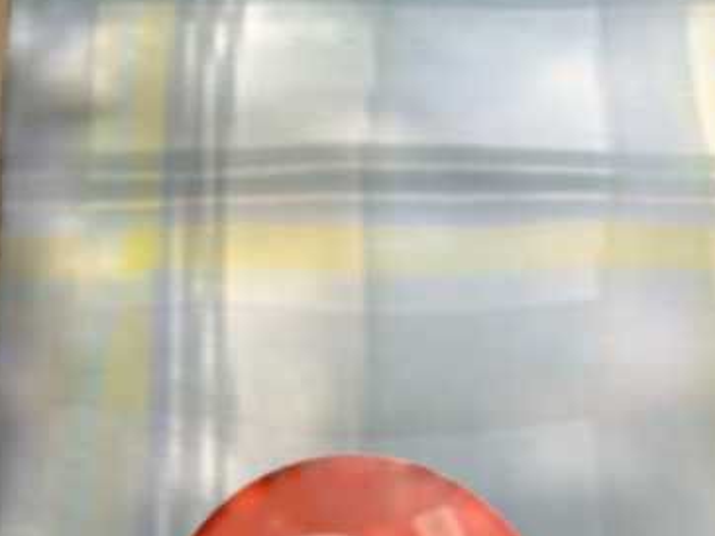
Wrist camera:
Operator: Point (30,120) — depth (inches)? Use a full sentence.
Robot: The depth of point (30,120) is 8.3 in.
Operator: What's the camera's distance to point (486,275) (inches)? Use a full sentence.
Robot: The camera is separated from point (486,275) by 8.0 in.
Operator: Is point (509,334) nearer than 20 in to the camera or not? Reply YES or NO.
Robot: YES
Operator: Point (533,470) is how far from point (486,275) (inches)? Use a full sentence.
Robot: The vector from point (486,275) to point (533,470) has a length of 1.1 in.
Operator: Checking: how far is point (189,171) from my camera right now (inches)? Use a full sentence.
Robot: The z-distance from the camera to point (189,171) is 8.1 in.
Operator: How far away from the viewer does point (323,374) sit (inches)? Use a full sentence.
Robot: Along the camera's viewing axis, point (323,374) is 7.7 in out.
